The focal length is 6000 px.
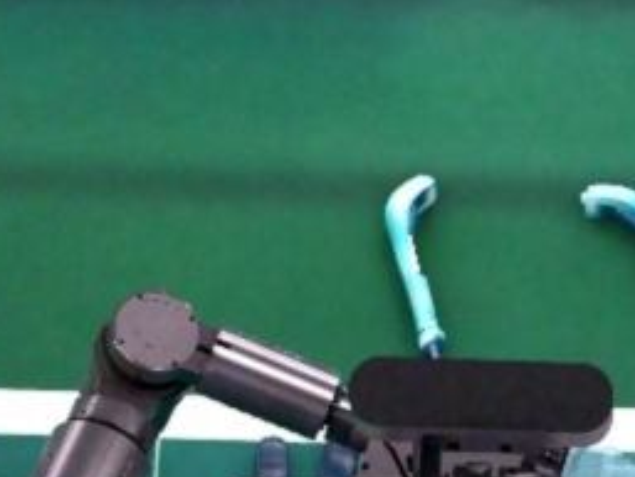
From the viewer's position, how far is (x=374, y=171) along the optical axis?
4.510m

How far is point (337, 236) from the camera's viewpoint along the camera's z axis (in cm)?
447.2

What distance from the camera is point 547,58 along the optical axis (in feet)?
15.012

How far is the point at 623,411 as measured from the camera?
435.3cm

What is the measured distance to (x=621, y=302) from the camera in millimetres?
4426

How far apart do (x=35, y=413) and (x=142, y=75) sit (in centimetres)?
33.6

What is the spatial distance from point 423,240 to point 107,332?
43.9 centimetres

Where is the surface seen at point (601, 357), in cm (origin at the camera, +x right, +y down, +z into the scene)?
(20.8, 8.7, 439.5)

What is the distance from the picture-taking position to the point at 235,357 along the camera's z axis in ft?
13.351

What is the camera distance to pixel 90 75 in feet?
15.014

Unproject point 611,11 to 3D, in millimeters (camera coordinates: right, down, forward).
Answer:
(225, -174, 4604)

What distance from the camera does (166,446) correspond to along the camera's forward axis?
4.344 meters

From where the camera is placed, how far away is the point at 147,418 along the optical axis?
4073 millimetres

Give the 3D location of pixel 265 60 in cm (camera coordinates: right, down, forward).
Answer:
(-4.0, -13.6, 458.1)
